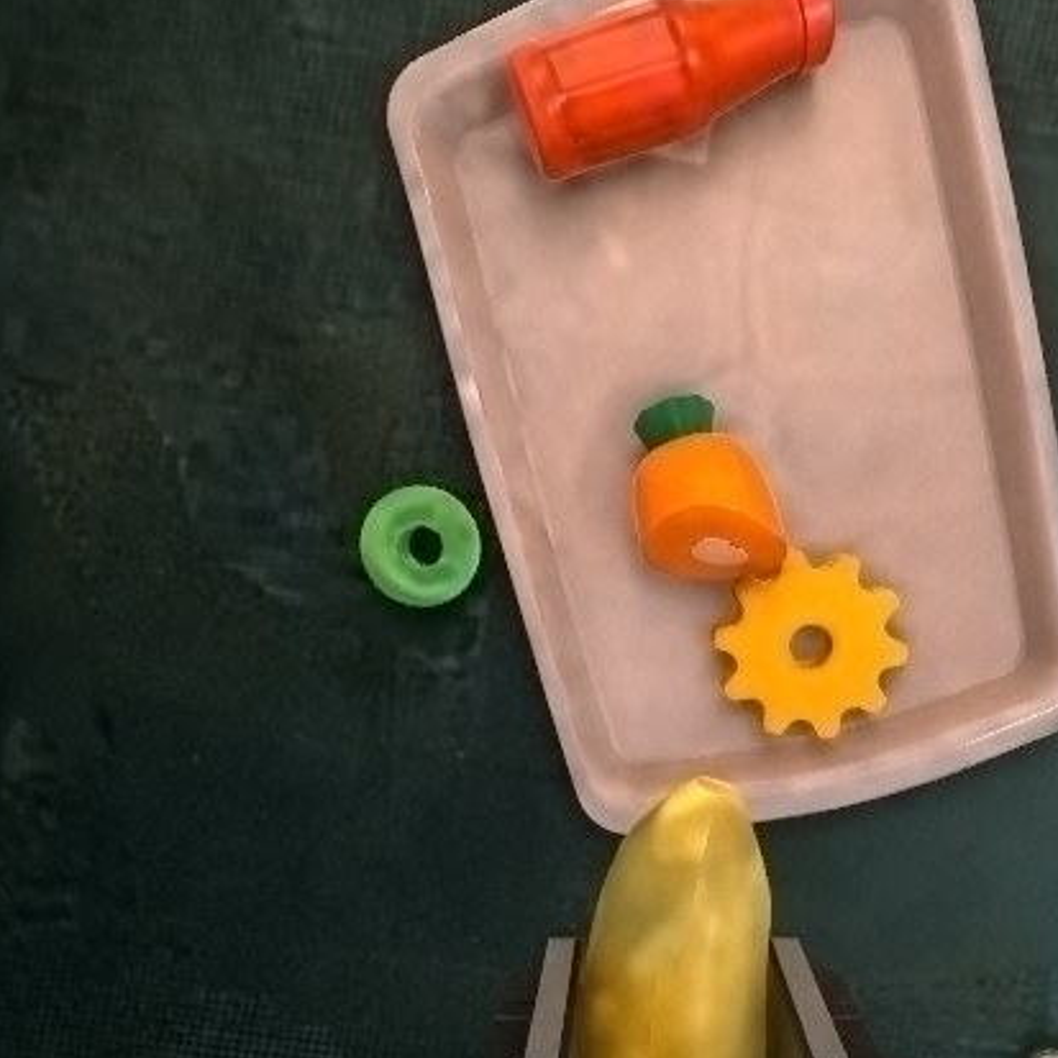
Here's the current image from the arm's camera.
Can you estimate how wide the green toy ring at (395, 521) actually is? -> It measures about 3.3 centimeters.
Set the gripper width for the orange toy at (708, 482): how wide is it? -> Something like 3.4 centimeters.
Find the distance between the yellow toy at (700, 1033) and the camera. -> About 13.1 centimeters from the camera.
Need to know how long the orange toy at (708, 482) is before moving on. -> It's about 4.9 centimeters long.
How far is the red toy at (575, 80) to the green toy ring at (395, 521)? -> Roughly 11.4 centimeters.
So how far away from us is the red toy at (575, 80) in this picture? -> The red toy at (575, 80) sits about 18.0 centimeters away.
